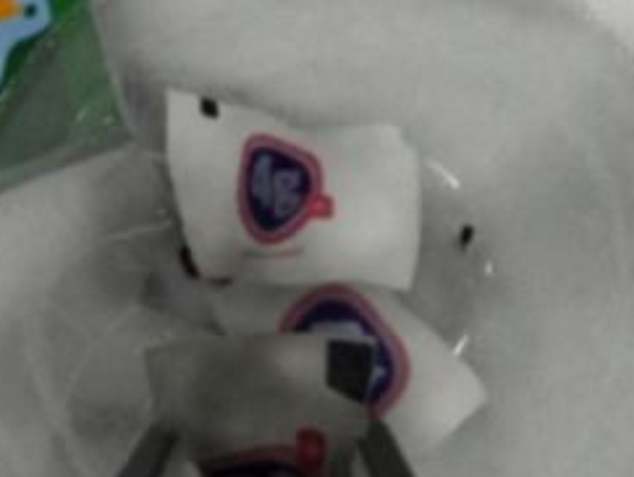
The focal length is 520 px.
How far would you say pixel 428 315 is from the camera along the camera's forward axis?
0.108m

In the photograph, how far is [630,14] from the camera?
12.1 cm

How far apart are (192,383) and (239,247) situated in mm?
37

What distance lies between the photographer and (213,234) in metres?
0.095

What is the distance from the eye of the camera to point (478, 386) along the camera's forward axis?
0.102 meters

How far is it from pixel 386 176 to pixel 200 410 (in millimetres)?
57

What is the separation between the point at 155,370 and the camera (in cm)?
7.0

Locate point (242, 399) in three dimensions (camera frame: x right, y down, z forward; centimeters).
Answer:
(-1.0, 2.2, 6.8)

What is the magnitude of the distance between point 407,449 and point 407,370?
17 millimetres

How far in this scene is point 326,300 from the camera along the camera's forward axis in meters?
0.101

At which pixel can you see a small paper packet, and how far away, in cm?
(297, 182), 10.3 cm

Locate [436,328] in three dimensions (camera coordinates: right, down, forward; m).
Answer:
(0.026, 0.020, 0.109)

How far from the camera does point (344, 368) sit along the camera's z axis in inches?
2.96

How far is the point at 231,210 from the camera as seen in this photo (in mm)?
99
